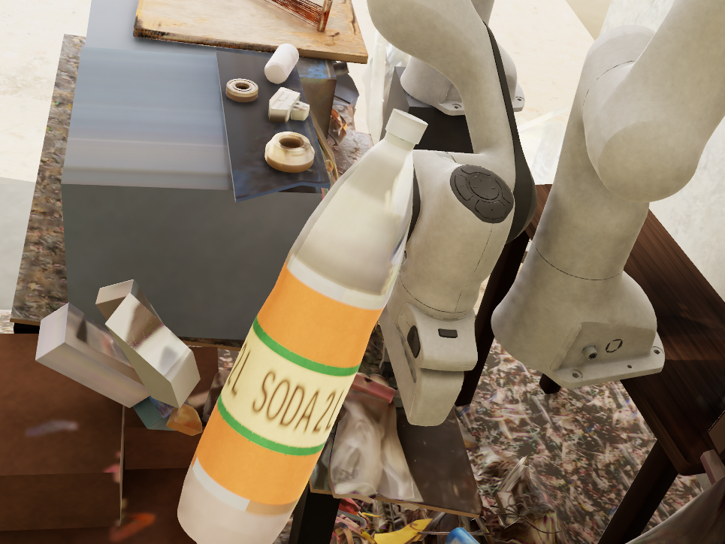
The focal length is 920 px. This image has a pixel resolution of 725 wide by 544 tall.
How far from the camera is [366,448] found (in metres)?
0.981

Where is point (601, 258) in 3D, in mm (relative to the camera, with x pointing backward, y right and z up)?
(-1027, 267, 16)

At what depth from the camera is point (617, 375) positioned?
1.129 m

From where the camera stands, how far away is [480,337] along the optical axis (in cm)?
174.0

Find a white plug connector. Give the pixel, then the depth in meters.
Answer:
(282, 112), 0.990 meters

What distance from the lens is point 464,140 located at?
1.636 m

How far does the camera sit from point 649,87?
87.0 cm

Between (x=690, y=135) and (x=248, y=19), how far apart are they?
614mm

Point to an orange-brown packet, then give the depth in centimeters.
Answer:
(179, 423), 88.5 centimeters

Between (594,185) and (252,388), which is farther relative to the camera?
(594,185)

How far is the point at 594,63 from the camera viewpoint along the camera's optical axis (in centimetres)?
97.9

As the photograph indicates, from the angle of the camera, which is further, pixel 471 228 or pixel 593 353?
pixel 593 353

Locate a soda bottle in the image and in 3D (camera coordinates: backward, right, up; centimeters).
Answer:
(219, 503), at (-86.2, -13.5, -21.8)

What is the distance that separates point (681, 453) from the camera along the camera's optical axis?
3.861 ft

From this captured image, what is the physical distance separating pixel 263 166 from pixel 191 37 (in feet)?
1.038

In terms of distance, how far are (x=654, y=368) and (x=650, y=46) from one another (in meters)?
0.439

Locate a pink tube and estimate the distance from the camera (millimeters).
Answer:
(362, 386), 1025 millimeters

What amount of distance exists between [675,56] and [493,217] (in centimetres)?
22.7

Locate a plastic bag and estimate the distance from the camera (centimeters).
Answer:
(371, 430), 99.5 centimeters

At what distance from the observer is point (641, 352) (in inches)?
45.46

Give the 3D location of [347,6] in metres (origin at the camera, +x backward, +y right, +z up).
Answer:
(-1.292, -0.021, 0.375)
